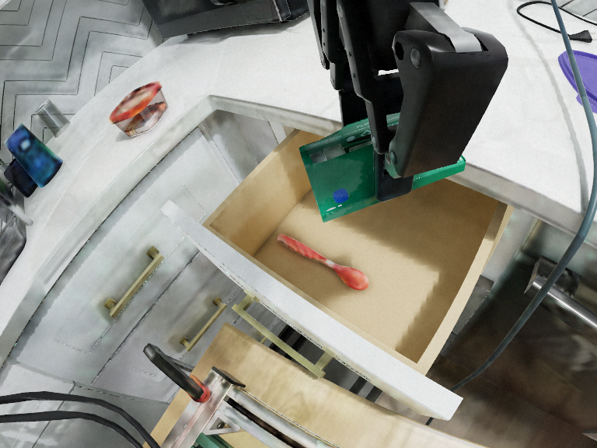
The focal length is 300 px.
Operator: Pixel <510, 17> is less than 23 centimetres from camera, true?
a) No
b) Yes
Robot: a) No
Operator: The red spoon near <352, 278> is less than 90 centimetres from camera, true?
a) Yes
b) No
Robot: a) Yes
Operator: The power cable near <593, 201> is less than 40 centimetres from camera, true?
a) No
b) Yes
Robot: b) Yes
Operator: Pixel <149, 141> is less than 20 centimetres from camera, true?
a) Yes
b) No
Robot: b) No
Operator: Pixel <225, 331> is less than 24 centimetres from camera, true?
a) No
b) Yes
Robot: a) No
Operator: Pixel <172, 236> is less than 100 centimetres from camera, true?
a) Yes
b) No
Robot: a) Yes
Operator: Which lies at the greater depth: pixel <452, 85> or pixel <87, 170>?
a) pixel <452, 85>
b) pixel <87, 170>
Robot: b) pixel <87, 170>
